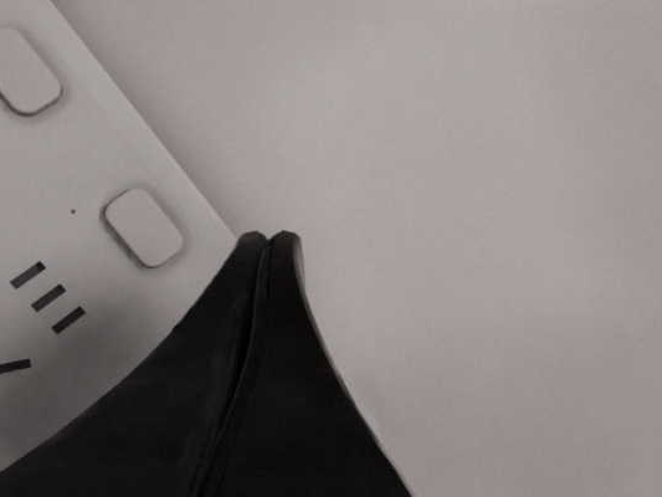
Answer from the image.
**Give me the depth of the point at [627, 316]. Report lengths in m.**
0.239 metres

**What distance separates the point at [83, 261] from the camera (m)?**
0.135 metres

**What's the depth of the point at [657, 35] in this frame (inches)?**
9.9 inches

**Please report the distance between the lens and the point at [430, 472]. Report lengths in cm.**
20.0 centimetres

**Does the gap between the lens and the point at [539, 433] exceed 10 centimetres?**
yes

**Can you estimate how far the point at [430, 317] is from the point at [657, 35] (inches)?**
6.5 inches

